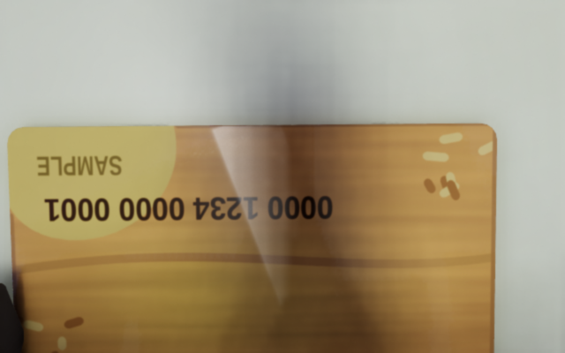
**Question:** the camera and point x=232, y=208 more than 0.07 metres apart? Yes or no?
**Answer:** yes

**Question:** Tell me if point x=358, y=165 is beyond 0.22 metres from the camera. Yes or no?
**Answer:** no

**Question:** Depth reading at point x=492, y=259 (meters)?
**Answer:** 0.098 metres

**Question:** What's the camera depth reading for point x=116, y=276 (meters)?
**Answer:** 0.098 metres

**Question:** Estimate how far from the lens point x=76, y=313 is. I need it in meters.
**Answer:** 0.098 metres

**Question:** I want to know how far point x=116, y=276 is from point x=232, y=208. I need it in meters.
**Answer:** 0.024 metres

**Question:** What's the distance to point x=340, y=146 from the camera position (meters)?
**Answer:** 0.097 metres

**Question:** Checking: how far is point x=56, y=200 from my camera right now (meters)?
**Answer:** 0.097 metres

